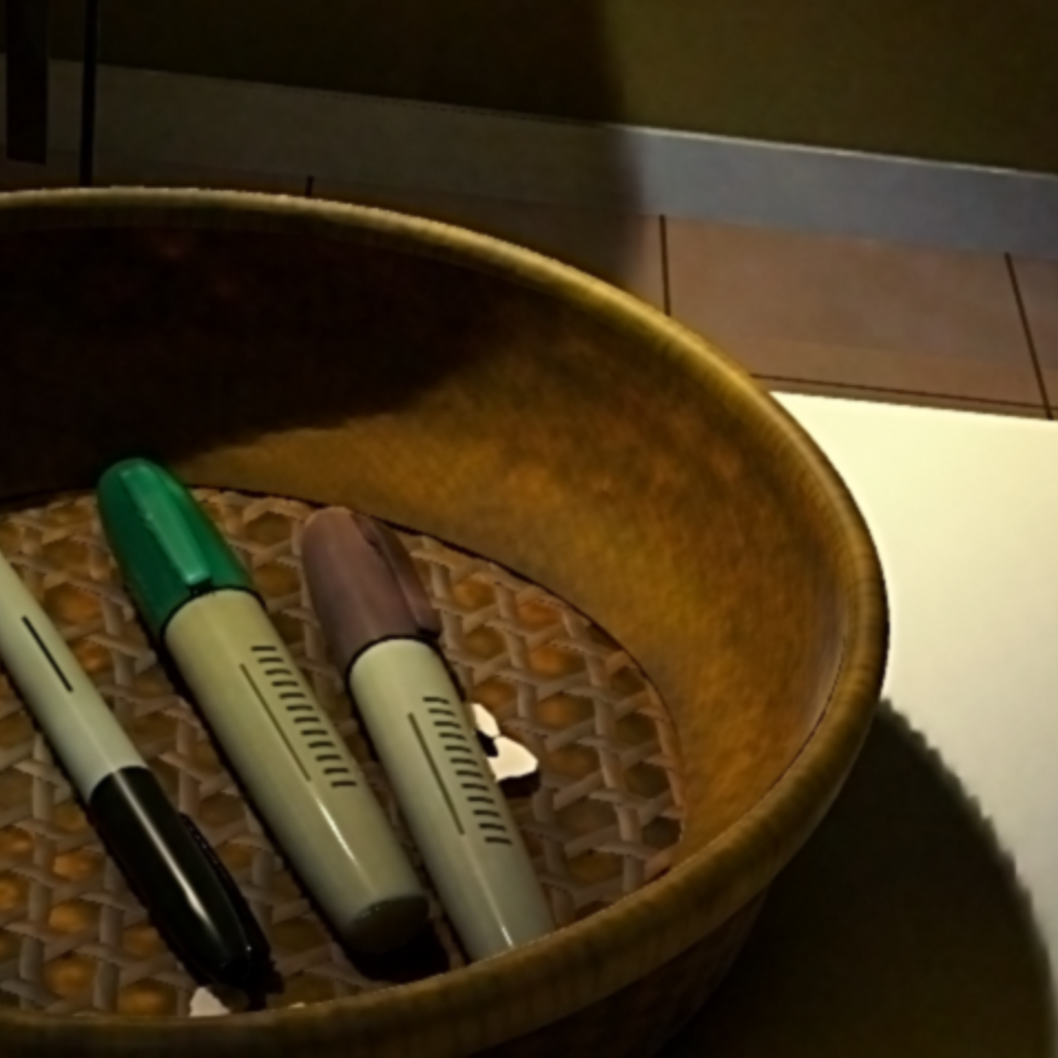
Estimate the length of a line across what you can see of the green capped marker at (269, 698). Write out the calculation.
Physical span ≈ 1.9 cm
Edge pixels: (215, 731), (305, 677)
Span in pixels = √((305 − 215)² + (731 − 677)²) = 105 px
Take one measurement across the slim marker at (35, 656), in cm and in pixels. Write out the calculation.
Physical span ≈ 1.2 cm
Edge pixels: (8, 674), (64, 639)
Span in pixels = √((64 − 8)² + (674 − 639)²) = 66 px
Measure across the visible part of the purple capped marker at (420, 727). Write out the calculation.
Physical span ≈ 1.7 cm
Edge pixels: (374, 746), (464, 710)
Span in pixels = √((464 − 374)² + (746 − 710)²) = 97 px
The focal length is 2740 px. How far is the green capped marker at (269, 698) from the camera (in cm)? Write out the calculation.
Depth = focal length × physical span ÷ span in pixels = 2740 × 1.9 ÷ 105 = 49.6 cm
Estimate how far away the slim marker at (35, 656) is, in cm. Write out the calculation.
Depth = focal length × physical span ÷ span in pixels = 2740 × 1.2 ÷ 66 = 49.8 cm
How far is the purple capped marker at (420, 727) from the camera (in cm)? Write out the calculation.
Depth = focal length × physical span ÷ span in pixels = 2740 × 1.7 ÷ 97 = 48.0 cm
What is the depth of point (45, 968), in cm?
45.7
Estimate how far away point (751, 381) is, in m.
0.545
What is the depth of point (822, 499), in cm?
51.6
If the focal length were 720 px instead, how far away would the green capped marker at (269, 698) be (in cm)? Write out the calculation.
Depth = focal length × physical span ÷ span in pixels = 720 × 1.9 ÷ 105 = 13.0 cm
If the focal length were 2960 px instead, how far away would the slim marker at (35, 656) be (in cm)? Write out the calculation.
Depth = focal length × physical span ÷ span in pixels = 2960 × 1.2 ÷ 66 = 53.8 cm
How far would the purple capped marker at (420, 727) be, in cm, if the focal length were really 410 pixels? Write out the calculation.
Depth = focal length × physical span ÷ span in pixels = 410 × 1.7 ÷ 97 = 7.2 cm
